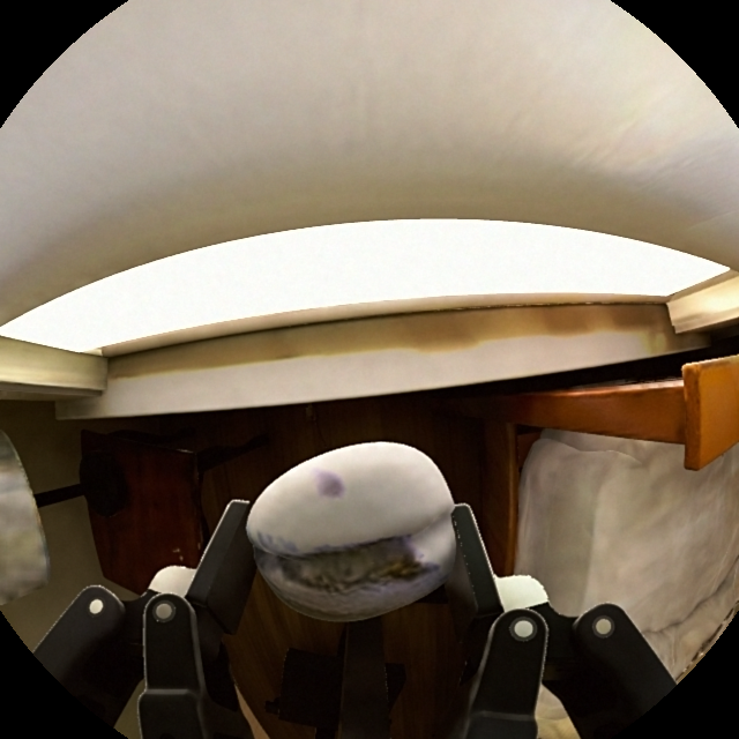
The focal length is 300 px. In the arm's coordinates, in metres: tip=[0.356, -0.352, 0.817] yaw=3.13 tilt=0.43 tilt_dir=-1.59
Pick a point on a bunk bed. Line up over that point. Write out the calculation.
Bunk bed: pixel (707, 405)
Where the gripper would land: (366, 411)
Offset right in the image ~ 0.208 m
Offset up in the image ~ 0.026 m
Image right, in the arm's axes = (cos(yaw), sin(yaw)) = (cos(3.13), sin(3.13)) = (-1.000, 0.012)
Image up, in the arm's axes = (-sin(yaw), cos(yaw)) = (-0.012, -1.000)
Move = offset right * image right + offset up * image up = 0.208 * (-1.000, 0.012) + 0.026 * (-0.012, -1.000) = (-0.208, -0.024) m
Goal = tip + move = (0.356, -0.352) + (-0.208, -0.024) = (0.148, -0.376) m
Length of the move = sqrt((-0.208)**2 + (-0.024)**2) = 0.209 m
Lined up to begin with (within 0.02 m)? 0.209 >= 0.02, so no
